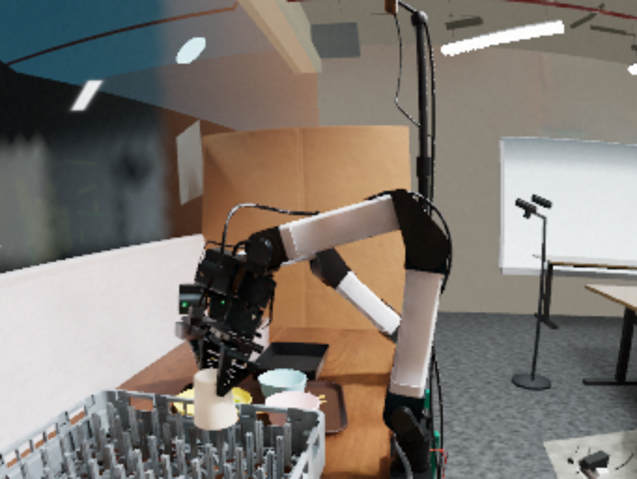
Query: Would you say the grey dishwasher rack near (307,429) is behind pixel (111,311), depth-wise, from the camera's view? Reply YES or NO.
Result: NO
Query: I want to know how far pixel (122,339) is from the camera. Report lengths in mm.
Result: 1238 millimeters
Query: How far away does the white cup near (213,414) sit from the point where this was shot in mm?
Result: 717 millimeters
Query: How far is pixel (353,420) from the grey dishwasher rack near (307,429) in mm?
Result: 210 millimeters
